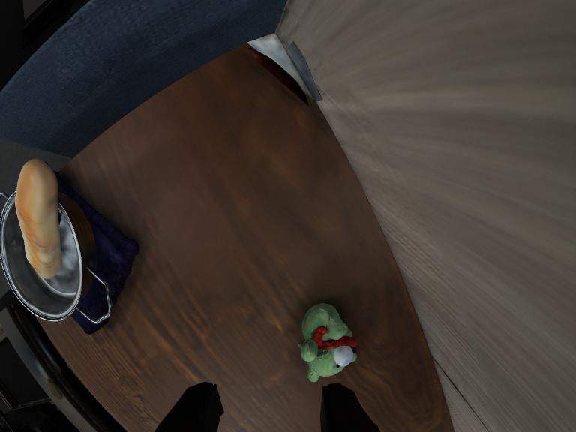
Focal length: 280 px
> So how far away from us is the green plush toy seen at <325, 354> in this picture?
(A) 11 inches (B) 7 inches
B
> If I'm looking through this camera, how far away is the surface at <36, 305>?
(A) 6 inches (B) 3 inches
A
> Quick one: depth of the baguette seen at <37, 239>?
(A) 20 inches (B) 41 inches (C) 5 inches (D) 10 inches
C
